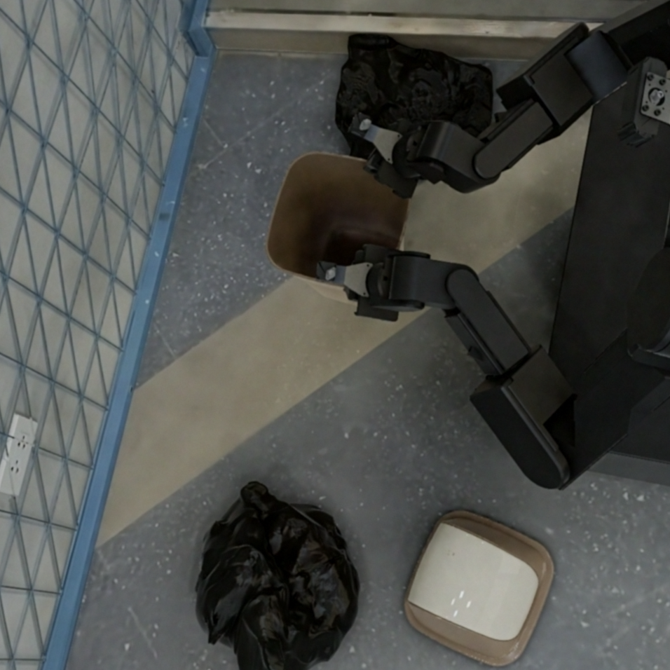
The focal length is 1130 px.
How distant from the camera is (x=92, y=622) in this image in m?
1.977

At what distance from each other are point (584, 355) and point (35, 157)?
878 millimetres

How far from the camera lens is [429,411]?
6.389 ft

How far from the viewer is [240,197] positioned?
2138 mm

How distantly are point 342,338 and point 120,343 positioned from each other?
1.341 ft

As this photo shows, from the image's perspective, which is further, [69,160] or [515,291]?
[515,291]

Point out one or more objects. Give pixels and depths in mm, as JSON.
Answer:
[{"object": "full black garbage bag", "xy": [294, 593], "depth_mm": 1788}]

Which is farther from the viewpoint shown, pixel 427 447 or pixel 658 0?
pixel 427 447

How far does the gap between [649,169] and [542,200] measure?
304 mm

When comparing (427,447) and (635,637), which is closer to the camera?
(635,637)

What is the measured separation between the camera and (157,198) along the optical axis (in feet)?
7.039

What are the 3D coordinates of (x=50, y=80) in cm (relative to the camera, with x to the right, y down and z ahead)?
(-43.5, -38.9, 171.9)

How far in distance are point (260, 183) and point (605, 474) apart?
2.728ft

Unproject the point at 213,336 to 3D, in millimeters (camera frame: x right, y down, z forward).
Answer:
(-223, 3, 2072)

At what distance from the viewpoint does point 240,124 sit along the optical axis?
7.154ft

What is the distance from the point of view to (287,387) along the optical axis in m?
2.015

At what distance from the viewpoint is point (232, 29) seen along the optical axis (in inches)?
84.53

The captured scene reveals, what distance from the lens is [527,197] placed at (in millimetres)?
2013
